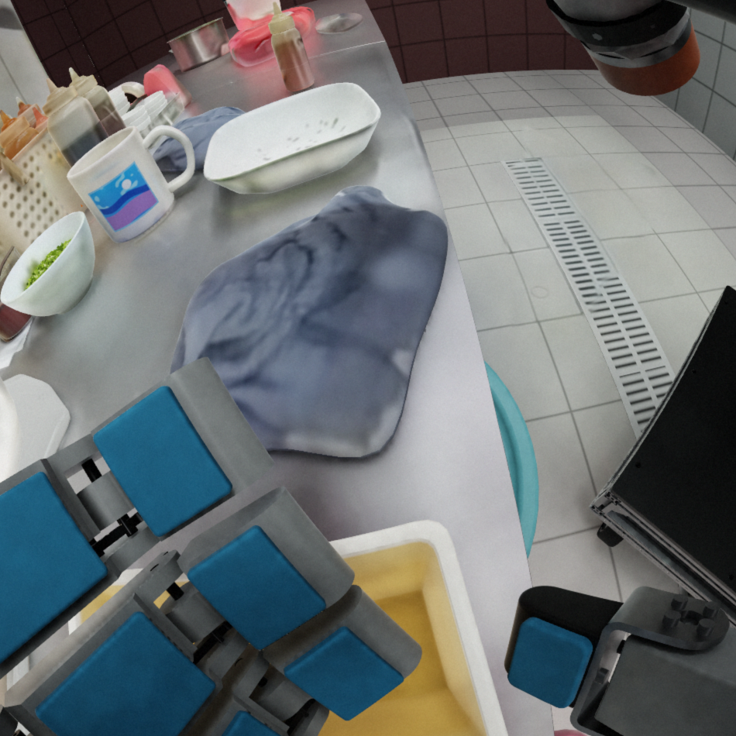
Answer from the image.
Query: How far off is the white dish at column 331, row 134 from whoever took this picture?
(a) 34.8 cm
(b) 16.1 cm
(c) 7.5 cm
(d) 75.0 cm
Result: a
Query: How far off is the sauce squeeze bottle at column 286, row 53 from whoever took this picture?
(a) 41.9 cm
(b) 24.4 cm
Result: a
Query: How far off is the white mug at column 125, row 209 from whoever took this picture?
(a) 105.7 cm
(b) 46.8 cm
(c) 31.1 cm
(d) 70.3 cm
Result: c
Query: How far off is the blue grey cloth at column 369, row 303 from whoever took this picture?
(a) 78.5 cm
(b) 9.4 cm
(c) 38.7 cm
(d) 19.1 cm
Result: d
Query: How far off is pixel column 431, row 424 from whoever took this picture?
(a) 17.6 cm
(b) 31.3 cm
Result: a
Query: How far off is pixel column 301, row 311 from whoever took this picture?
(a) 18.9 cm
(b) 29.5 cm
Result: a
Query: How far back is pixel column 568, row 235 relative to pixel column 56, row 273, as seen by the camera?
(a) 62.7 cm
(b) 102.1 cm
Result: b
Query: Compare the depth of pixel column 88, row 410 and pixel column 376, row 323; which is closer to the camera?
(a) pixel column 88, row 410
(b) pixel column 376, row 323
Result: b
